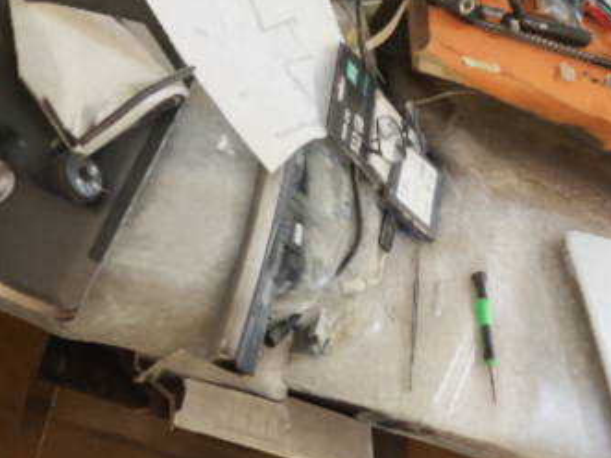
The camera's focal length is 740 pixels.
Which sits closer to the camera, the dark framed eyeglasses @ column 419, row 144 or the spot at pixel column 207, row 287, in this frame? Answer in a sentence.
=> Checking the dark framed eyeglasses @ column 419, row 144 against the spot at pixel column 207, row 287, the one with less depth is the spot at pixel column 207, row 287.
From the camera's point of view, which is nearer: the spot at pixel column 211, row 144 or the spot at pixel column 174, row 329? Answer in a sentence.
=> Comparing how far the spot at pixel column 211, row 144 and the spot at pixel column 174, row 329 are from the camera, the nearer is the spot at pixel column 174, row 329.
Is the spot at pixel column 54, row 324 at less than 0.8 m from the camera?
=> Yes
